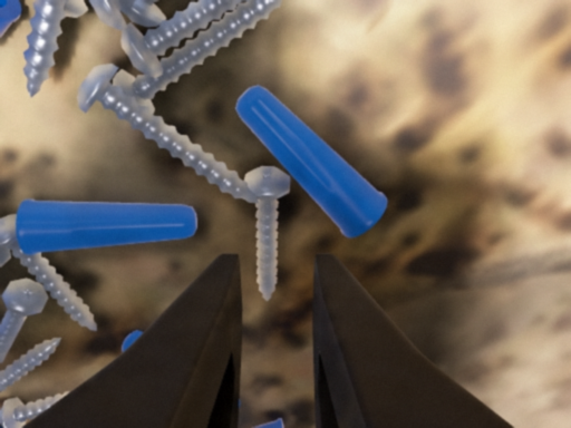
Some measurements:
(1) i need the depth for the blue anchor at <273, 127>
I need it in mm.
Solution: 80
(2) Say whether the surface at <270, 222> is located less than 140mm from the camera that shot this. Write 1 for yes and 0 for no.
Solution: 1
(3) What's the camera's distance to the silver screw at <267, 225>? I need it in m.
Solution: 0.091
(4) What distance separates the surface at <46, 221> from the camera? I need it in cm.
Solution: 8.8
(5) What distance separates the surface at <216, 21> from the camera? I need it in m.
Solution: 0.075
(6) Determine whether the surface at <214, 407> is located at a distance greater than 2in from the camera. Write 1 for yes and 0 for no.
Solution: 1
